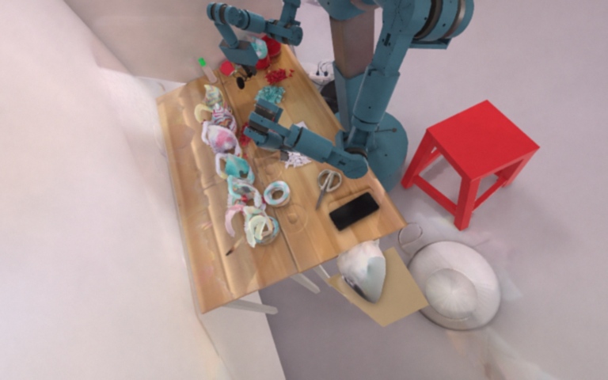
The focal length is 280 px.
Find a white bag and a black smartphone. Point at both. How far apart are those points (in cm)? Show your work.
White bag: at (371, 266), depth: about 88.0 cm
Black smartphone: at (352, 214), depth: about 95.7 cm
Offset across the image: about 16.7 cm
Depth offset = 95.7 - 88.0 = 7.7 cm
Straight-line distance = sqrt(offset across the image^2 + depth offset^2) = sqrt(16.7^2 + 7.7^2) = 18.4 cm
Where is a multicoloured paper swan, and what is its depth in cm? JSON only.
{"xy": [218, 118], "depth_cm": 123.2}
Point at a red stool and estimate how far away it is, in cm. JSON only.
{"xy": [476, 150], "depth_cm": 126.7}
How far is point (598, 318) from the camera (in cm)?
127.7
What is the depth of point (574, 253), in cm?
140.8
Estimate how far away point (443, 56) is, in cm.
216.5
